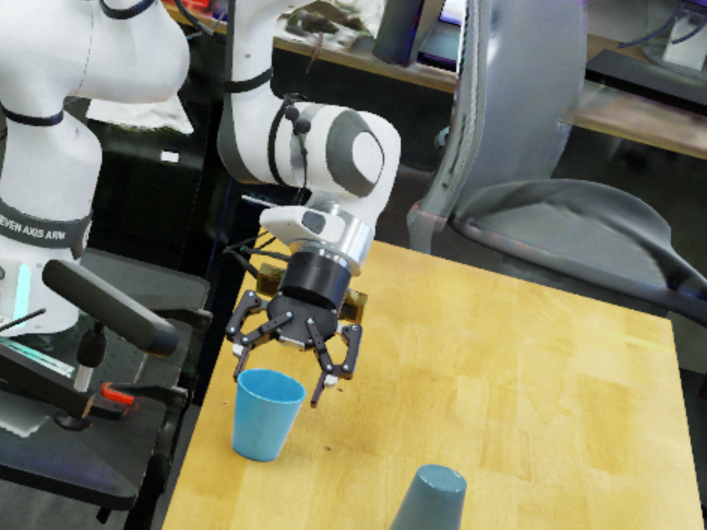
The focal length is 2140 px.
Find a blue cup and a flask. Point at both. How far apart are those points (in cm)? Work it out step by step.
Blue cup: pixel (263, 403), depth ~ 233.9 cm
Flask: pixel (403, 30), depth ~ 407.9 cm
Gap across the image ~ 64.1 cm
Depth gap = 407.9 - 233.9 = 174.0 cm
Total distance = sqrt(gap across the image**2 + depth gap**2) = sqrt(64.1**2 + 174.0**2) = 185.4 cm
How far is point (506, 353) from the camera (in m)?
2.82
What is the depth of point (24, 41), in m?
2.38
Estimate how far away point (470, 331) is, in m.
2.86
